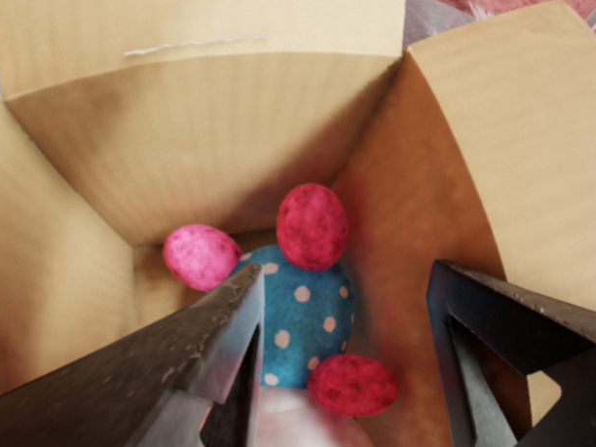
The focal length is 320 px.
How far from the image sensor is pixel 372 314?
0.14 metres

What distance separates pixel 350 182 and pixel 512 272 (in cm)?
9.7

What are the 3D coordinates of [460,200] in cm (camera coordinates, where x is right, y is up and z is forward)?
(4.4, 0.6, 7.8)

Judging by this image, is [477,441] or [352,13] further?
[352,13]

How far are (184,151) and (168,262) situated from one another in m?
0.07

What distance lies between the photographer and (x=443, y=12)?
0.41 meters

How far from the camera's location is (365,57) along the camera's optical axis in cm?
8.9

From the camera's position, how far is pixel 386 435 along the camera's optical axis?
0.14 meters

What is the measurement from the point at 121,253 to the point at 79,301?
2.83 inches

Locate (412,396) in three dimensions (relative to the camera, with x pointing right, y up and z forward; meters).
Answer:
(0.047, -0.071, 0.112)

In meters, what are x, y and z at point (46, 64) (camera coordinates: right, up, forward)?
(-0.071, 0.045, 0.062)

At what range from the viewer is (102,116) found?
0.09 meters

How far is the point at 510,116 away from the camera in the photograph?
6.9cm

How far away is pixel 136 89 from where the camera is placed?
3.14 inches

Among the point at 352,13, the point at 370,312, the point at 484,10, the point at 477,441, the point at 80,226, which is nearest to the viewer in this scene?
the point at 477,441

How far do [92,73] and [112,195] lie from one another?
0.07 m

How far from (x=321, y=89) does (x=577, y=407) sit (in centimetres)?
10.7

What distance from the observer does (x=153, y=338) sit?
0.126ft

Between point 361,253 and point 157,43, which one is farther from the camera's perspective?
point 361,253

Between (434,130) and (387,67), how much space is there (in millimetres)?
29

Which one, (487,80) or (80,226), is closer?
(487,80)

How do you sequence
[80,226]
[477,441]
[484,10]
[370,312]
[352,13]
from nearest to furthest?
[477,441] → [352,13] → [80,226] → [370,312] → [484,10]

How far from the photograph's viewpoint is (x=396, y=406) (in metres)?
0.13
